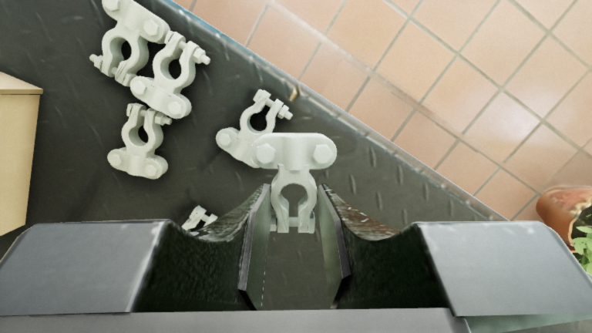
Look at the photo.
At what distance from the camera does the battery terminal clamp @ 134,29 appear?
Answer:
Somewhere near 0.186 m.
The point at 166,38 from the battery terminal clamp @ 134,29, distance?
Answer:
About 0.023 m apart.
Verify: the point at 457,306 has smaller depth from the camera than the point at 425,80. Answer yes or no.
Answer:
Yes.
